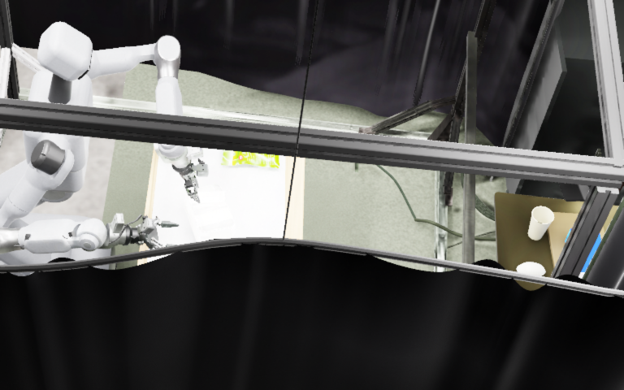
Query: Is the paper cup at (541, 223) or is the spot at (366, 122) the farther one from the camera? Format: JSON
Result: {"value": "spot at (366, 122)"}
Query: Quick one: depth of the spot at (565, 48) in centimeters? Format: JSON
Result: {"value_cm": 470}
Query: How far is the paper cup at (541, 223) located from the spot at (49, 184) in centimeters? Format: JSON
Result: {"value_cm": 177}
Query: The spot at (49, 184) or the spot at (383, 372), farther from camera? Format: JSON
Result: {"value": "spot at (49, 184)"}
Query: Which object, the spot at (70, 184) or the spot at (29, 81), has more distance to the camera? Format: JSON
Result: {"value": "spot at (29, 81)"}
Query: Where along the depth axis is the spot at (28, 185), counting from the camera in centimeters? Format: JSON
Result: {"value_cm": 374}
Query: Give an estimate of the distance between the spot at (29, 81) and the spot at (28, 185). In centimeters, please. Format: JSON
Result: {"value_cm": 194}
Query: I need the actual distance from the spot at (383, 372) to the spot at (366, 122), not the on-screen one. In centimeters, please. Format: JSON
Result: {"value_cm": 311}
